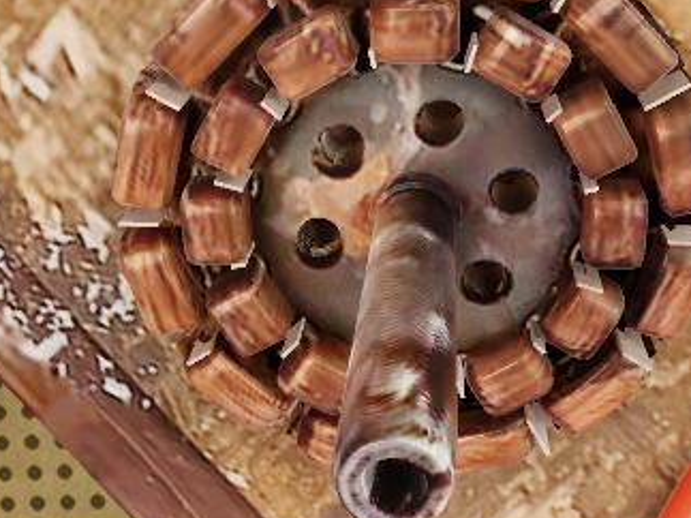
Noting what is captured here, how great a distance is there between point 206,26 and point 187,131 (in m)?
0.027

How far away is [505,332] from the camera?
22.5 centimetres

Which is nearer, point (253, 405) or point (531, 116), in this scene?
point (531, 116)

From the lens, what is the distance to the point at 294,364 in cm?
22.1

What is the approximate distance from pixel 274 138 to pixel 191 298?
40 mm

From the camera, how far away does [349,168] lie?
211 mm

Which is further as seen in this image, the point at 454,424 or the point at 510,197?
the point at 510,197

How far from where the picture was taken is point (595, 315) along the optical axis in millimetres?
208

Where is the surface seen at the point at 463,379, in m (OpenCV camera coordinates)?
(0.027, 0.027, 0.225)

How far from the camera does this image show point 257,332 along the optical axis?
0.713 feet

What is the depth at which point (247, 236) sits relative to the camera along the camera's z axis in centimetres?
21.5

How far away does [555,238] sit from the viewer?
214 millimetres

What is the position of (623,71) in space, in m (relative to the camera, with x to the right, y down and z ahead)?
(0.054, -0.037, 0.188)

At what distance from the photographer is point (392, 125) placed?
20.6 cm

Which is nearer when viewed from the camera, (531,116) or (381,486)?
(381,486)

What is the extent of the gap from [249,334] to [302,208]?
29mm

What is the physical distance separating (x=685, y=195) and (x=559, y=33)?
0.138ft
